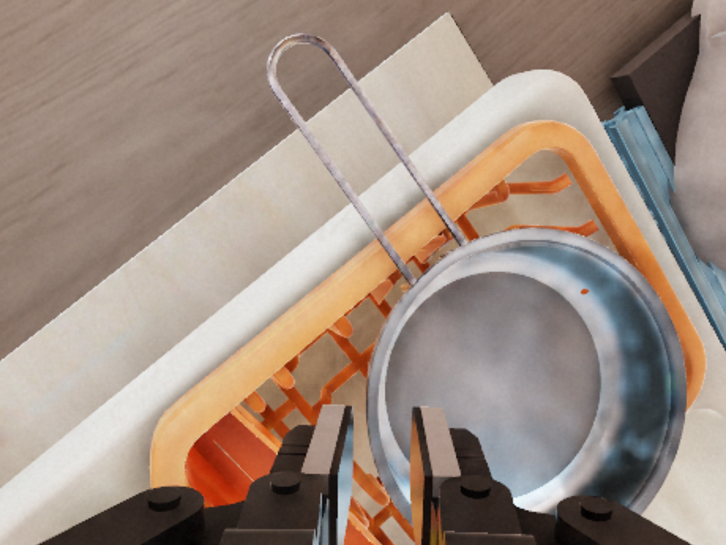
How far do you reckon the orange drying rack near (243, 439) is from pixel (597, 98)? Use a full sentence.
Answer: Pixel (597, 98) lies at a distance from the orange drying rack near (243, 439) of about 23.6 centimetres.
Of pixel (360, 207) and the orange drying rack near (243, 439), which is a longer way from the camera? Use a full sentence.
Answer: For pixel (360, 207) versus the orange drying rack near (243, 439), the deeper object is the orange drying rack near (243, 439).
Less than 13 centimetres between the lens and the metal pan near (578, 386)?
Answer: No
farther from camera: pixel (553, 124) or pixel (433, 471)? Use a full sentence.
Answer: Looking at pixel (553, 124) and pixel (433, 471), the one further back is pixel (553, 124).
Estimate the extra distance from the camera to pixel (485, 82) compared with pixel (431, 451). Use a full sentence.
Answer: The distance from the camera to pixel (485, 82) exceeds that to pixel (431, 451) by 18.4 centimetres.
How much distance separates the camera from pixel (35, 386)? Use a full sentence.
Answer: The distance from the camera to pixel (35, 386) is 27.7 centimetres.
depth of pixel (597, 98)
Use a full sentence.
Answer: The camera sees pixel (597, 98) at a depth of 33.8 centimetres.
